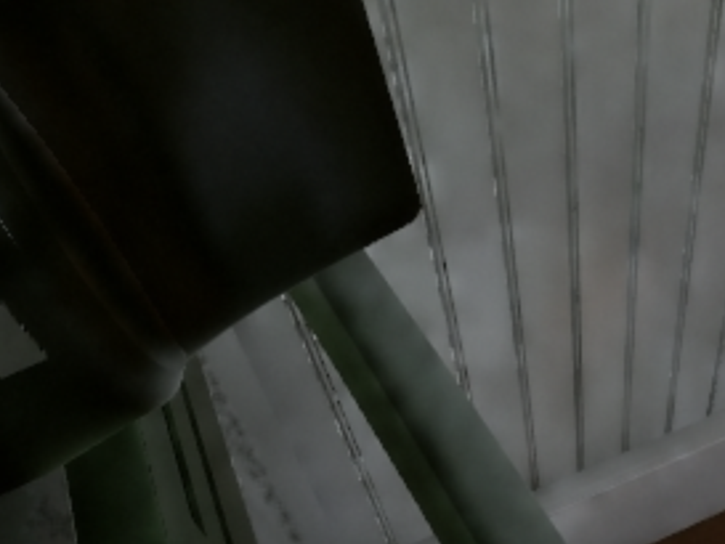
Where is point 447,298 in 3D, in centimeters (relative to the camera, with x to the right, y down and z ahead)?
(5.5, 1.7, 56.1)

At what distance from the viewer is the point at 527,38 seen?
443 mm

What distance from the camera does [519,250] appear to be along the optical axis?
1.805 feet

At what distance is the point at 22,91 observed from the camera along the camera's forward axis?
63 mm

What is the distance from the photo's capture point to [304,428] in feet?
1.997

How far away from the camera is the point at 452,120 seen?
0.465 meters

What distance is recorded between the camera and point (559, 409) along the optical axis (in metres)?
0.695

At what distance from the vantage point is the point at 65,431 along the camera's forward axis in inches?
2.68

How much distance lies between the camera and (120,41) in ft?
0.223

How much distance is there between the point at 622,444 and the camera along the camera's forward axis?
0.772 metres
